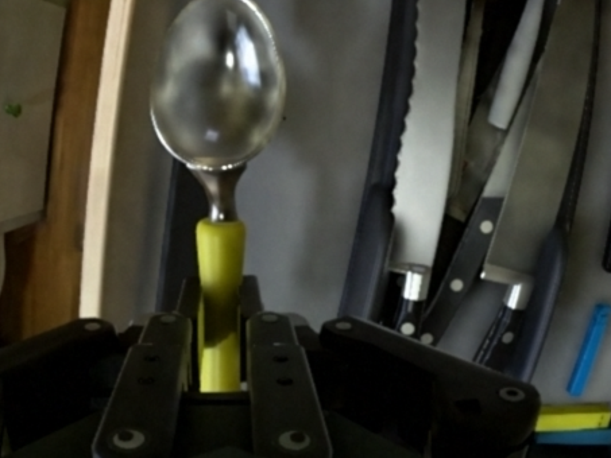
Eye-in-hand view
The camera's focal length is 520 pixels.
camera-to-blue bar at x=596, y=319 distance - 299 mm
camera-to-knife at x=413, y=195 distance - 277 mm
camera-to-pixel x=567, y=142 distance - 270 mm
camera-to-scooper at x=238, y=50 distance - 158 mm
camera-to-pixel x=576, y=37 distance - 253 mm
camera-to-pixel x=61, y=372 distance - 116 mm
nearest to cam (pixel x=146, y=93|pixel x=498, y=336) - pixel x=146, y=93
